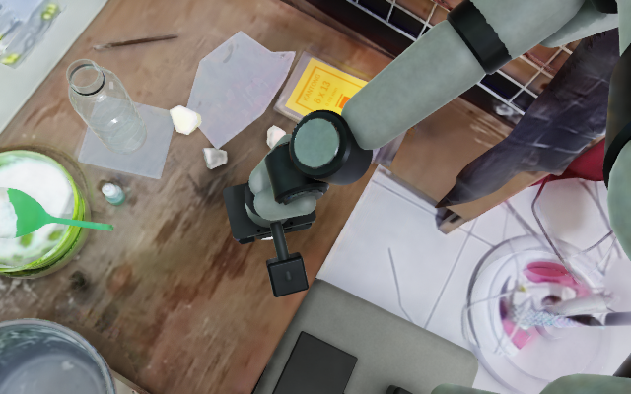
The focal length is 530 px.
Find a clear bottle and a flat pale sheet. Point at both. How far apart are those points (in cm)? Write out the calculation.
Clear bottle: at (120, 128), depth ≈ 68.1 cm
Flat pale sheet: at (231, 102), depth ≈ 79.7 cm
Offset in the image plane ≈ 13.5 cm
Depth offset = 79.7 − 68.1 = 11.6 cm
Straight-line distance = √(offset in the image plane² + depth offset²) = √(13.5² + 11.6²) = 17.8 cm
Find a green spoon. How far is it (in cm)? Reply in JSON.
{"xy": [20, 204], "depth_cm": 68.9}
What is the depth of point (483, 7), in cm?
41.2
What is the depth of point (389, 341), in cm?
127.2
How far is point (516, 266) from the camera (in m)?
1.499
